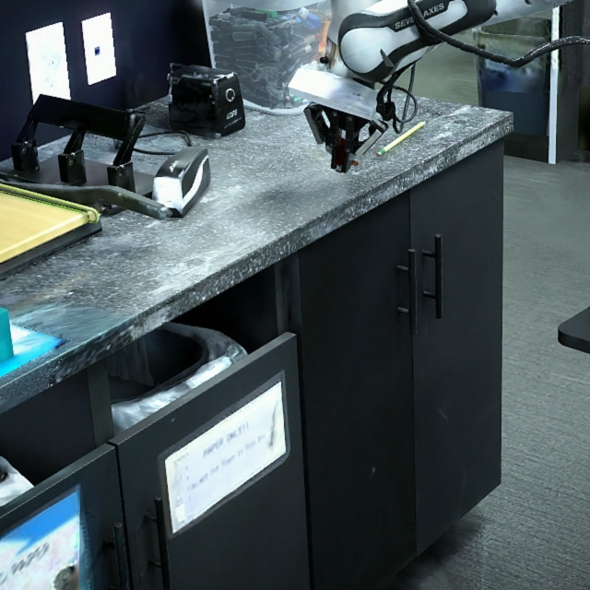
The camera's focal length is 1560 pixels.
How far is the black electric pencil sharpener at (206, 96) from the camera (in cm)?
283.0
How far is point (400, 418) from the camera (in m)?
2.706
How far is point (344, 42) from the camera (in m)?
2.151
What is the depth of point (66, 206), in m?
2.307
